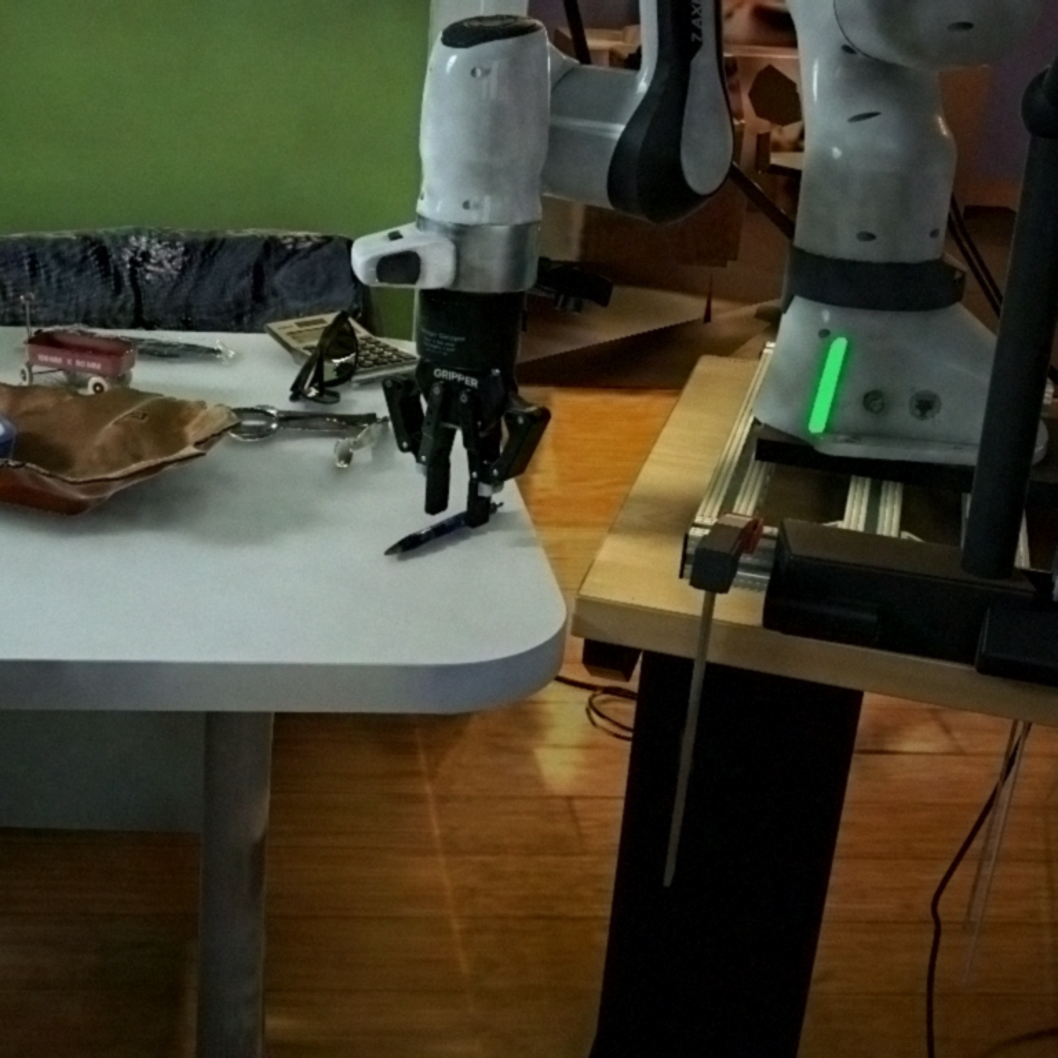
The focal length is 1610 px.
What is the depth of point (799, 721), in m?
1.35
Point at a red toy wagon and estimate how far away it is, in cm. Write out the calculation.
Location: (65, 343)
Opposite edges: (27, 338), (136, 352)
Apparent size = sqrt((136 - 27)**2 + (352 - 338)**2) = 110 px
Physical size ~ 10.4 cm
Distance = focal length * physical size / apparent size = 1610 * 10.4 / 110 = 152.2 cm
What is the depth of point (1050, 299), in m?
0.94
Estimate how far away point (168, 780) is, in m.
2.11
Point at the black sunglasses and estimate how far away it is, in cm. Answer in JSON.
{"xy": [336, 349], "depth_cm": 154.5}
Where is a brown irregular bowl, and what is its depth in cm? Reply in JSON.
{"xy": [119, 440], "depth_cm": 128.5}
